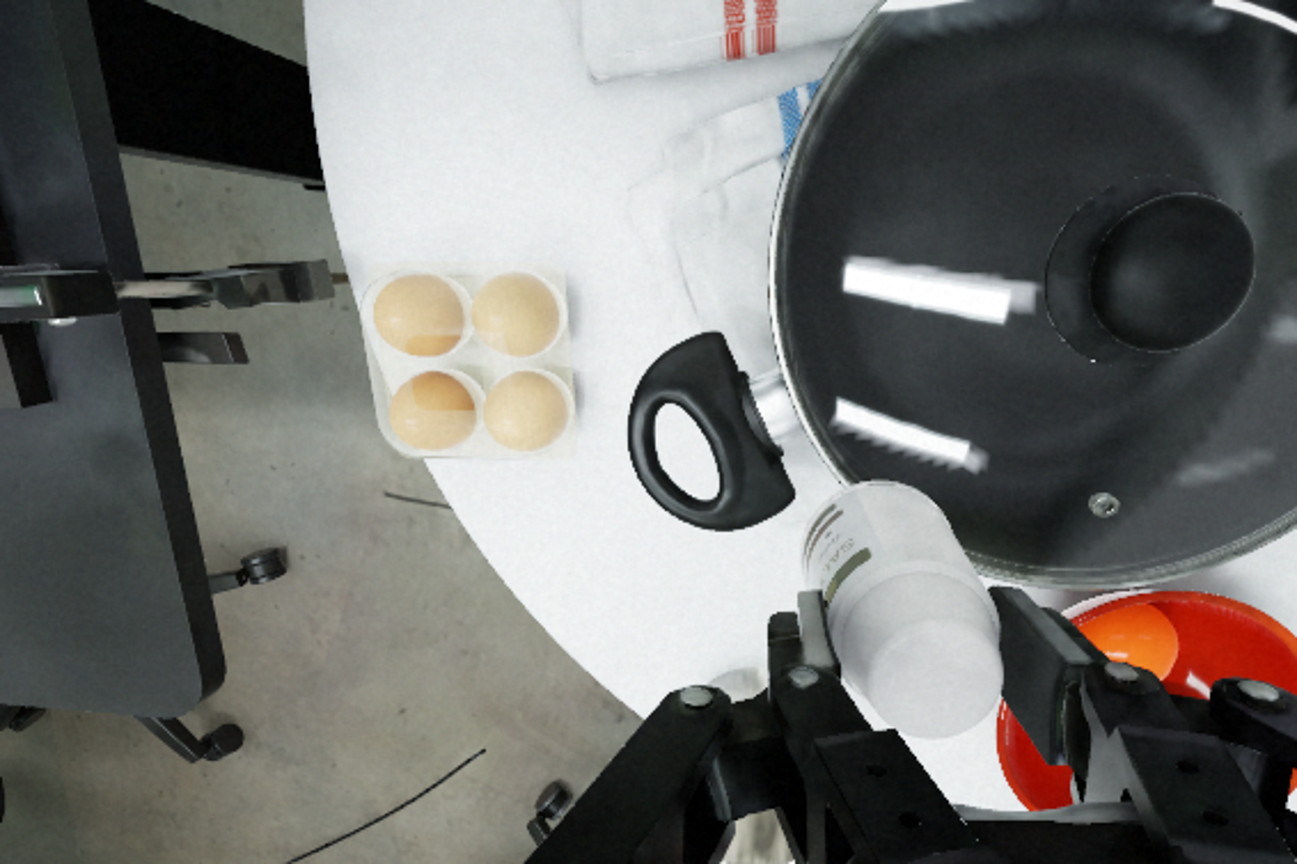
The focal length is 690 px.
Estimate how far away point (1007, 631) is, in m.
0.15
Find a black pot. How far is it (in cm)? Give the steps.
Position in the image: (757, 470)
Edges: (676, 344), (749, 526)
Size in the image = √((749 - 676)² + (526 - 344)²) = 196 px
Physical size ≈ 8.0 cm
Distance from the camera = focal length · physical size / size in the image = 690 · 8.0 / 196 = 28.2 cm
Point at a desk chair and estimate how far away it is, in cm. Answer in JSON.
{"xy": [168, 729], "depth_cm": 125.2}
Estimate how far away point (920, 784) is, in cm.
8.4
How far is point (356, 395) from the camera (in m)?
1.14
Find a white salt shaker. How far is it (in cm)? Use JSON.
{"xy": [942, 615], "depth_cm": 13.5}
